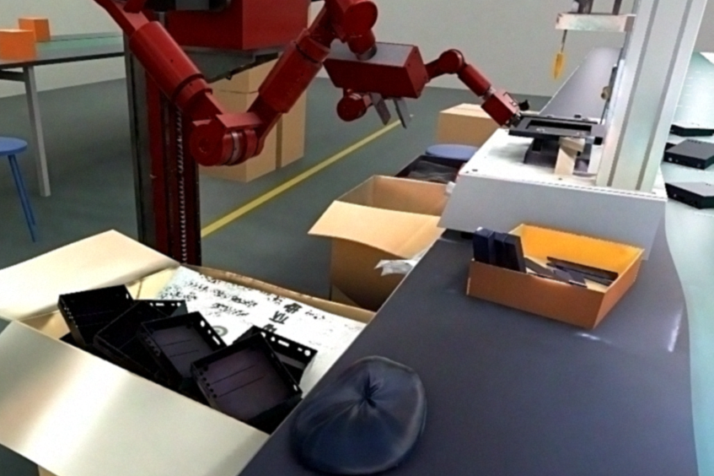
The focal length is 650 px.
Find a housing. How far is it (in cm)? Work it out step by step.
Location: (260, 384)
Edge pixels: (207, 400), (283, 364)
Size in pixels = sqrt((283 - 207)**2 + (400 - 364)**2) = 84 px
True size ~ 11.1 cm
Depth = focal length * true size / size in pixels = 650 * 11.1 / 84 = 85.9 cm
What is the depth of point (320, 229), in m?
1.85
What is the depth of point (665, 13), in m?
0.91
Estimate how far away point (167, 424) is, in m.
0.80
